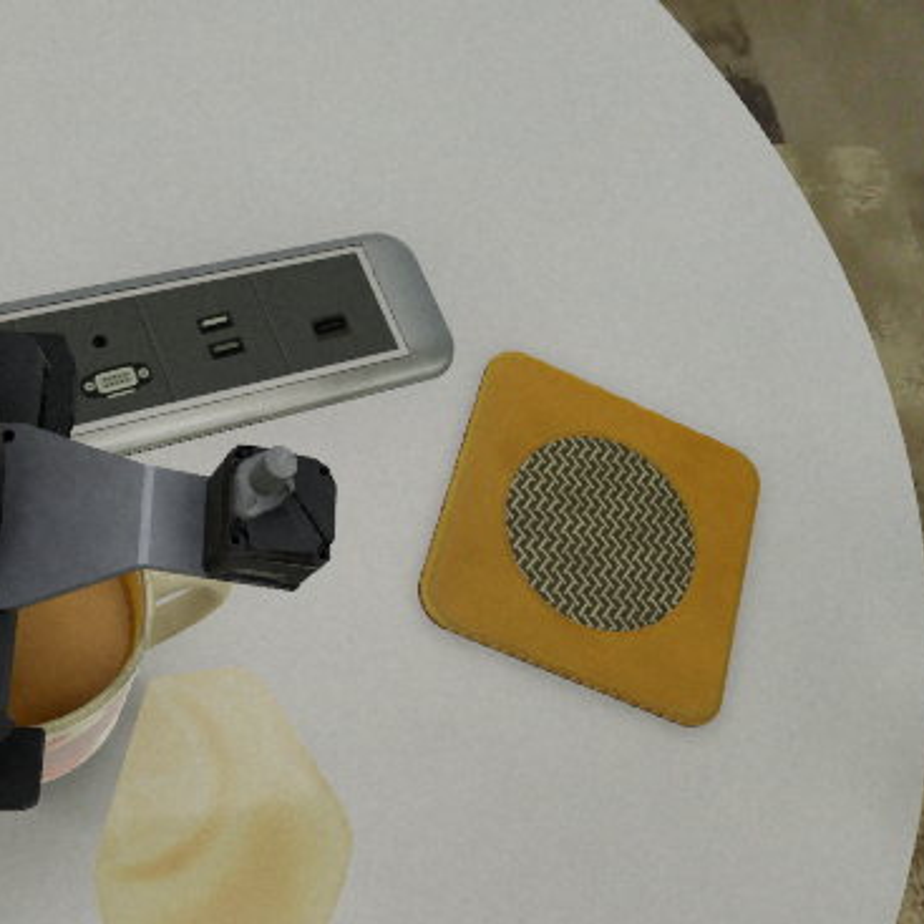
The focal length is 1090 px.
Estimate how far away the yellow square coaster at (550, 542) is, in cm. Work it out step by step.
Actual size ~ 15.2 cm
Edges: (450, 477), (740, 595)
Size in the image = sqrt((740 - 450)**2 + (595 - 477)**2) = 313 px
Depth = focal length * actual size / size in the image = 1090 * 15.2 / 313 = 52.9 cm
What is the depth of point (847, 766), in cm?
51.3
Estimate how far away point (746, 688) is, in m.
0.511
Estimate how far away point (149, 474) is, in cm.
25.6
